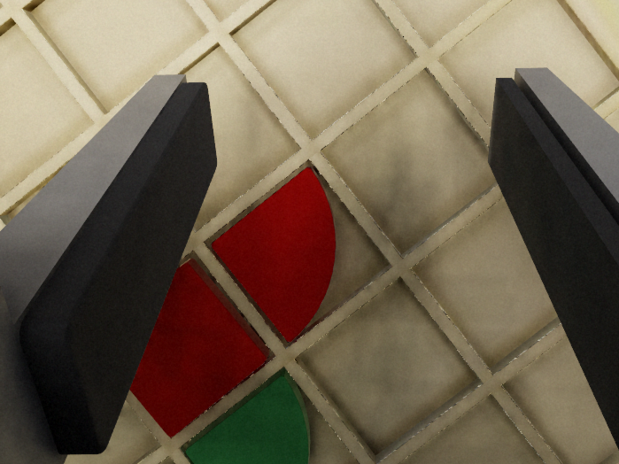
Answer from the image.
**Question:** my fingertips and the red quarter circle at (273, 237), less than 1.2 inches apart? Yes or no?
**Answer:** no

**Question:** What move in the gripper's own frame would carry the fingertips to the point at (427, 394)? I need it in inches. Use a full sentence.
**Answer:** Your fingertips get to the point at (427, 394) if you move the hand 1 inch to the right, 3 inches down and 1 inch forward.

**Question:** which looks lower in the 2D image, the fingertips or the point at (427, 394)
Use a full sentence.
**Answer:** In the 2D image, the point at (427, 394) appears lower than the fingertips.

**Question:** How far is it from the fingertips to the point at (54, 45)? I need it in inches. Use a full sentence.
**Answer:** From the fingertips, the distance to the point at (54, 45) comes to 3 inches.

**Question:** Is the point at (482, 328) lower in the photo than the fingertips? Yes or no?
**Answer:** Yes.

